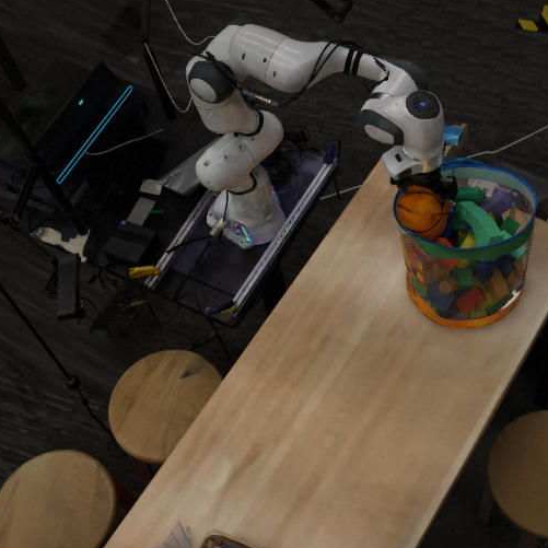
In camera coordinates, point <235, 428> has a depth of 8 ft.
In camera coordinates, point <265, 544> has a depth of 7 ft.
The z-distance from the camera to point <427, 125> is 6 ft.
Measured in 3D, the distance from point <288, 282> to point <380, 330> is 4 ft.
